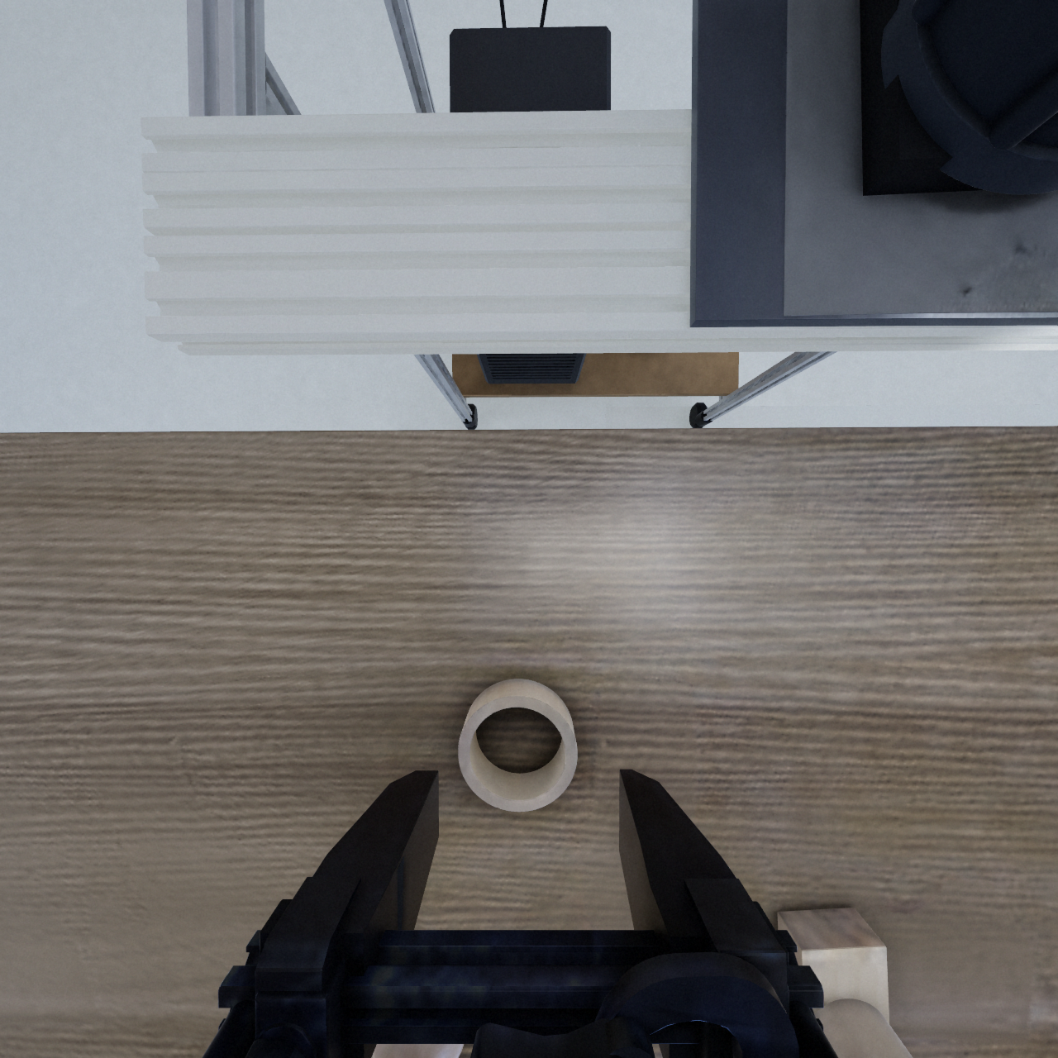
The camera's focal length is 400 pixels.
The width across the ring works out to 4 cm.
